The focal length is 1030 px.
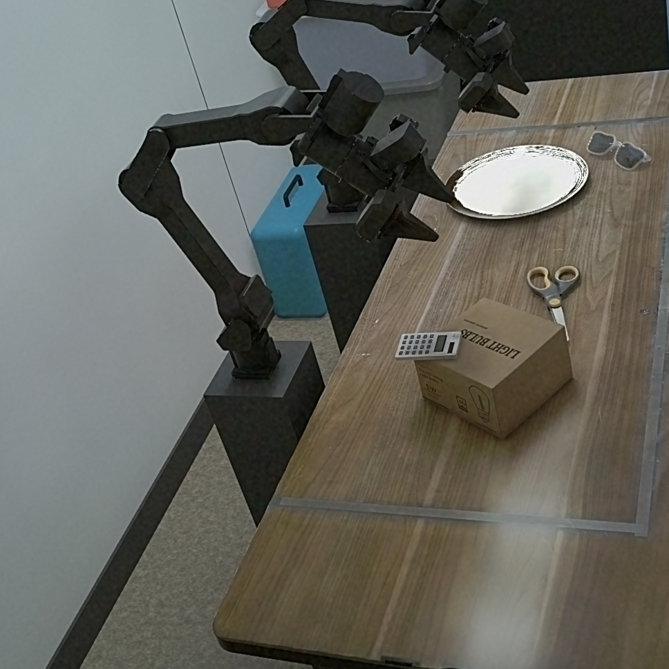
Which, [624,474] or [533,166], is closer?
[624,474]

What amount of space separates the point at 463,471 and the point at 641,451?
224 mm

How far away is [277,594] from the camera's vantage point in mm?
1261

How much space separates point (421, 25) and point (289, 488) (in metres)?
0.806

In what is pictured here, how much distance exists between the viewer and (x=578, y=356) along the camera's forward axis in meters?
1.489

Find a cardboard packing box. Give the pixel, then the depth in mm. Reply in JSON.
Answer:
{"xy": [496, 399], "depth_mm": 1350}

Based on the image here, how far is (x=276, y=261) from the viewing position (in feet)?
10.391

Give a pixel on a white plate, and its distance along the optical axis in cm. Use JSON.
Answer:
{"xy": [497, 184], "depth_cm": 192.9}

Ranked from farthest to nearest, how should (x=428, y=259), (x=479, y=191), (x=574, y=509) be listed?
(x=479, y=191) > (x=428, y=259) > (x=574, y=509)

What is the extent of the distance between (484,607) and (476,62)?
3.086 feet

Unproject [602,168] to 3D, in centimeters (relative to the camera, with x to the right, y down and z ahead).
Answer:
(48.7, -30.1, 189.3)

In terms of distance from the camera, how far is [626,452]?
131.8 cm

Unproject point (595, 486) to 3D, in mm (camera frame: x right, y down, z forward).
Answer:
(323, 188, 1284)

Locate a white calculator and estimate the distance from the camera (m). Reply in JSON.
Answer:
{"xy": [444, 344], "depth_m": 1.428}

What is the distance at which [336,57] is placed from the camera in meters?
3.223

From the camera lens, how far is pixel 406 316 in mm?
1667

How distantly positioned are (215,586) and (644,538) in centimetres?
146.4

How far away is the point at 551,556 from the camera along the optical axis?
3.979ft

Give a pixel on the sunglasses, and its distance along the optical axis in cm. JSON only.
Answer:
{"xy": [599, 144], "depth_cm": 192.7}

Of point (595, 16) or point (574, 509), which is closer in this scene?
point (574, 509)

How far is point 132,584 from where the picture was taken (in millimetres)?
2532
